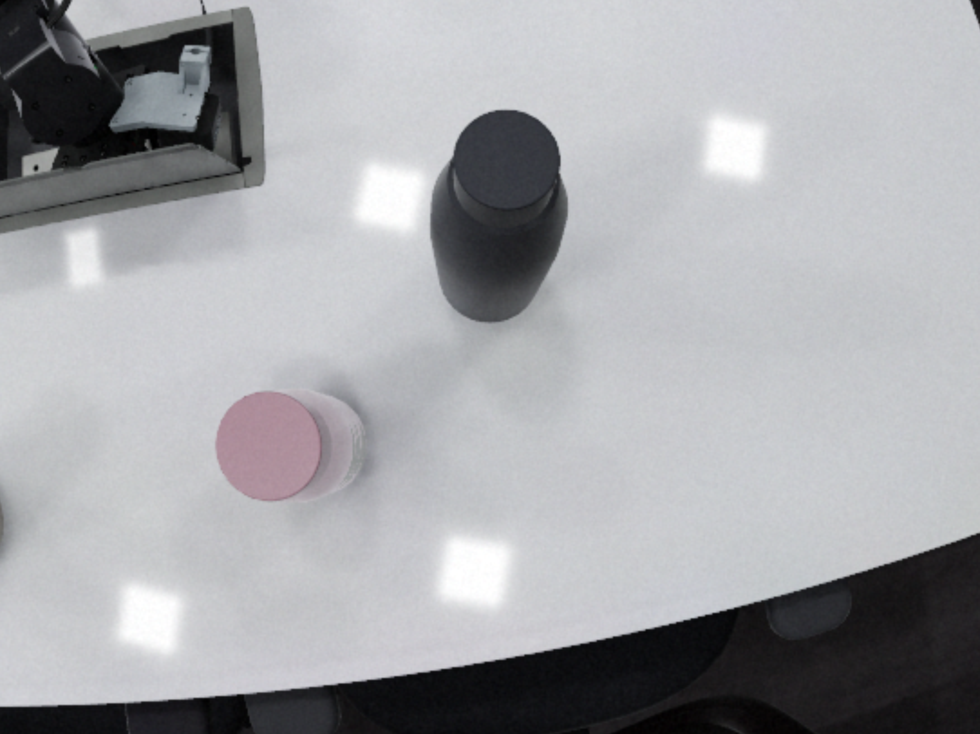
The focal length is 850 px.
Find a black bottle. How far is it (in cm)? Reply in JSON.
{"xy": [507, 277], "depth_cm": 43.7}
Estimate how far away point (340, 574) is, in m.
0.56
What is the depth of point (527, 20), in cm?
64.9
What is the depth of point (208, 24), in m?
0.63
